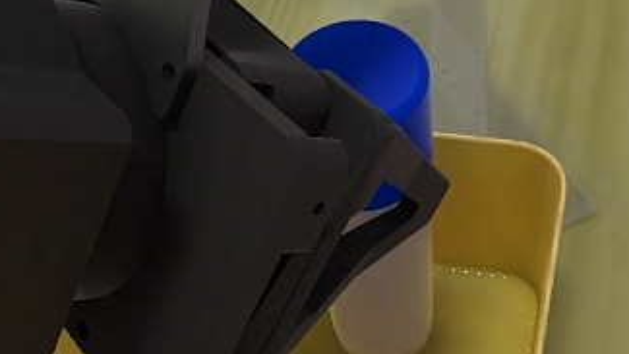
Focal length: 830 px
> From this vantage point, how far off is the surface at x=264, y=118? Report lengths in cm. Number only.
12.9
> what is distance of the surface at x=22, y=91 to the camera
Report lengths in cm. Number only.
11.0
> Does the camera see the surface at x=589, y=126 from a shorter distance than the surface at x=190, y=320?
no
> Camera-to-surface at x=515, y=51 range? Report lengths in cm. Number only.
40.5
> Give the depth of the surface at x=248, y=192 relative to the camera. Report lengths in cm. Number only.
13.2
> What's the camera's distance to the surface at x=107, y=277? Report lengths in cm. Number only.
14.8
